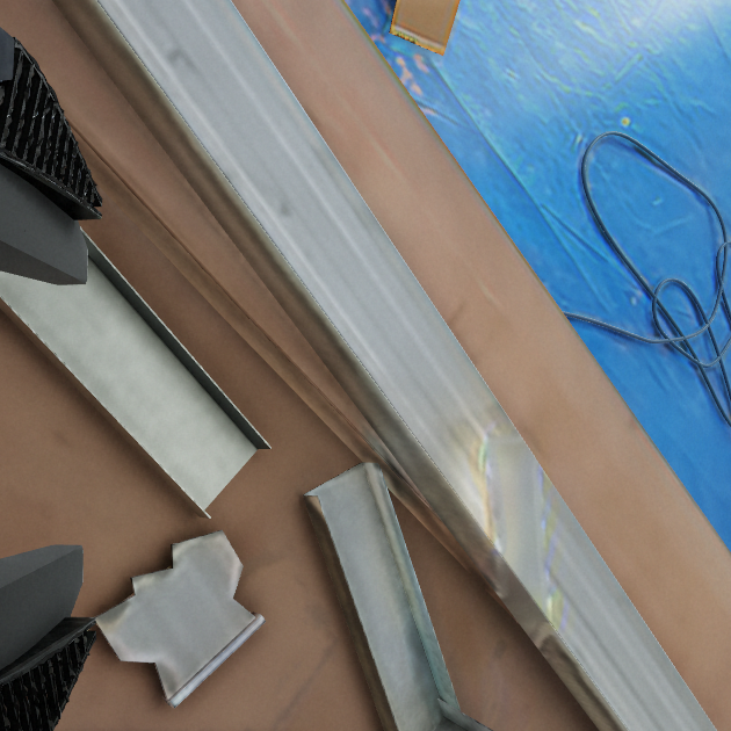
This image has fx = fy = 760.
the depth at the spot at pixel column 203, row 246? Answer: approximately 278mm
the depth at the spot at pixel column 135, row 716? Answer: approximately 266mm
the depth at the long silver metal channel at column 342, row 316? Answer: approximately 287mm
